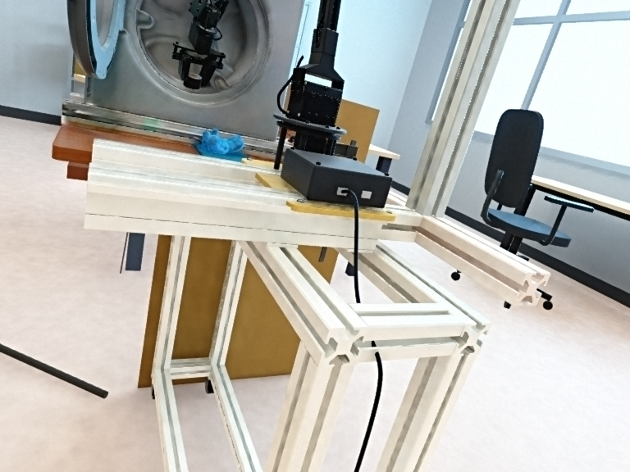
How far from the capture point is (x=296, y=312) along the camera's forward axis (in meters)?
0.381

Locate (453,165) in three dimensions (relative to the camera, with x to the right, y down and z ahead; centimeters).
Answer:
(17.5, -9.0, 52.4)

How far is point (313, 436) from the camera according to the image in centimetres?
38.3

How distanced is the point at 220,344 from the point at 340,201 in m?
0.816

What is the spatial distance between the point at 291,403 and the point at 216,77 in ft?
2.249

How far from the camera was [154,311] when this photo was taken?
110.4cm

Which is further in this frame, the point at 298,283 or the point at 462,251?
the point at 462,251

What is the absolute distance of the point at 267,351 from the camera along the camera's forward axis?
1.317m

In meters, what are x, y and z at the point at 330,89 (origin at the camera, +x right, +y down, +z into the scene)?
(0.021, -0.196, 0.555)

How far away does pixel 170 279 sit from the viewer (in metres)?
1.012

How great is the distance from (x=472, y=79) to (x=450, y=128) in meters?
0.058

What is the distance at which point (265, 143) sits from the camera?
861 mm

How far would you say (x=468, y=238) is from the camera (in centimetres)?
47.5

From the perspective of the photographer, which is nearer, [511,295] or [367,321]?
[367,321]

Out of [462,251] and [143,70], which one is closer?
[462,251]

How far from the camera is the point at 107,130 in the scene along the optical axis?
73.3 cm

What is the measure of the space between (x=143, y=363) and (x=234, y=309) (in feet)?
0.990

